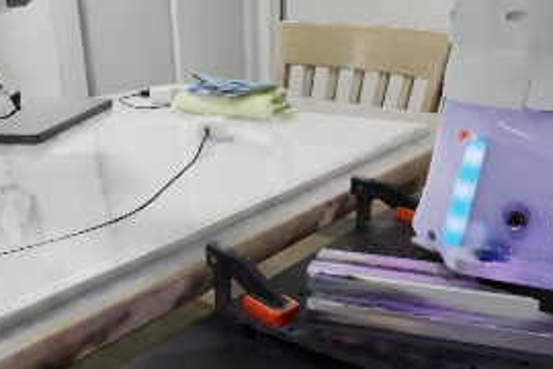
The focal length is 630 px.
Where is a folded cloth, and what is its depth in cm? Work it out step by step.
Position in the image: (250, 103)
Edge pixels: (170, 105), (284, 105)
Apparent size = 284 − 170 = 114 px
Actual size ≈ 20.8 cm
Depth = focal length × actual size ÷ apparent size = 630 × 20.8 ÷ 114 = 114.9 cm
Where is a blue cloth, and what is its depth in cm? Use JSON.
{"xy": [201, 89], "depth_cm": 113.9}
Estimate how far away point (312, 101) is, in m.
1.273
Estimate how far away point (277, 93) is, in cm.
106.7
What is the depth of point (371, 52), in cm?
134.8
